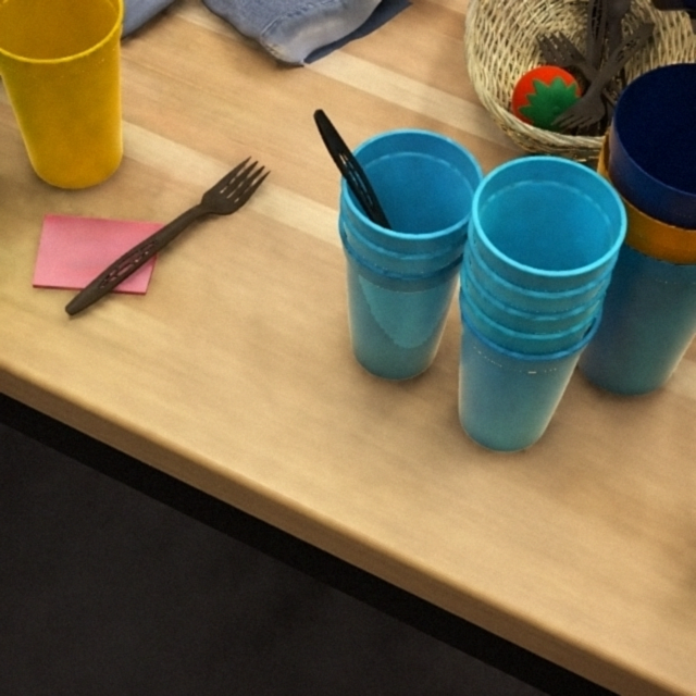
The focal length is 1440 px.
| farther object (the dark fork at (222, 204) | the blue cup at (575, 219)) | the dark fork |
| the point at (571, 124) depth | 913 millimeters |
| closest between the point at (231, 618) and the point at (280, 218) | the point at (280, 218) |
